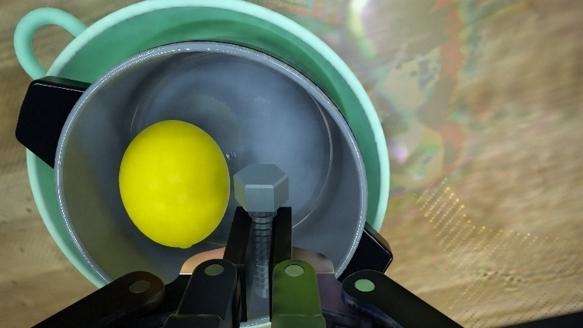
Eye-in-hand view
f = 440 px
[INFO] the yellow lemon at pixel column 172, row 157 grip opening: 0.053 m
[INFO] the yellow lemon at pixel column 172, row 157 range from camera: 0.182 m
